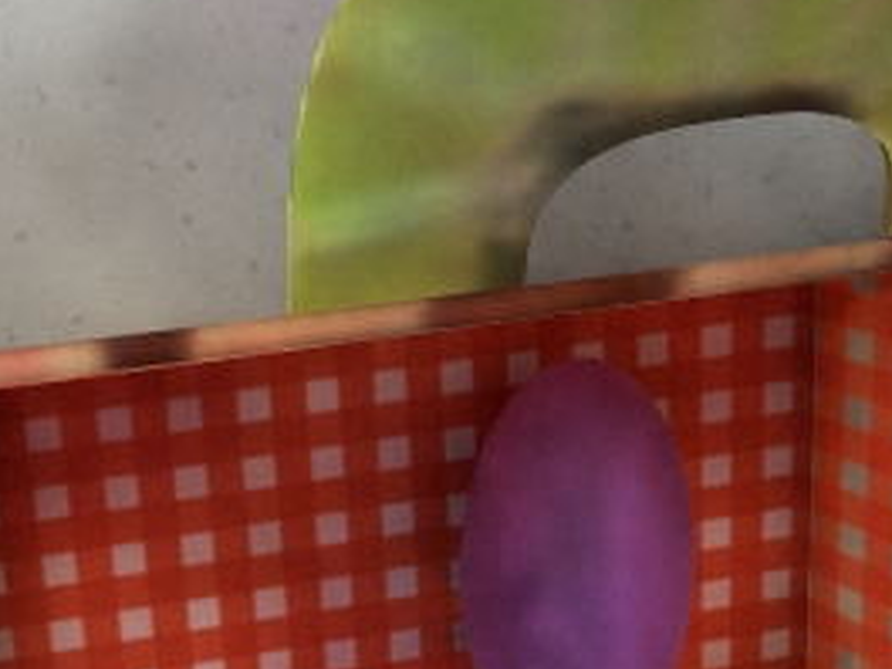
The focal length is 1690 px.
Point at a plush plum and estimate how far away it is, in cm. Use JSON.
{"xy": [609, 596], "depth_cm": 22.0}
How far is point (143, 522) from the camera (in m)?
0.259
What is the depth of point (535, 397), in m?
0.232
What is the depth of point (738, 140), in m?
0.264
